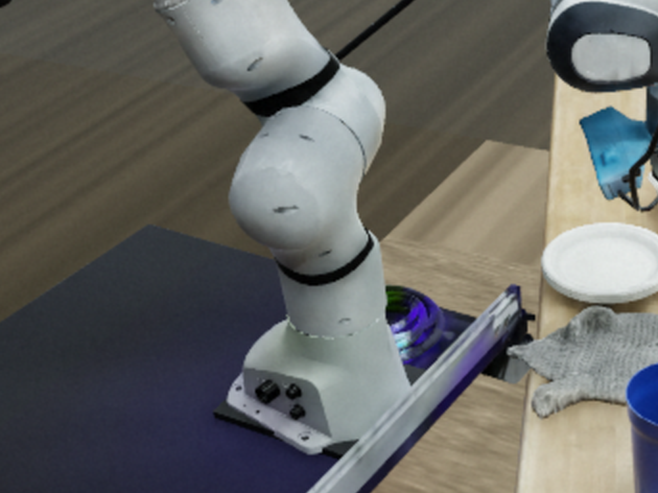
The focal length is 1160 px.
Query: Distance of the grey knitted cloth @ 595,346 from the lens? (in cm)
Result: approximately 120.6cm
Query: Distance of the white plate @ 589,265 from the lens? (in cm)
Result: approximately 133.6cm
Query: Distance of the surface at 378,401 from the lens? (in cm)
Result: approximately 130.5cm
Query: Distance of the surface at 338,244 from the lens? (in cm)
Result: approximately 117.0cm
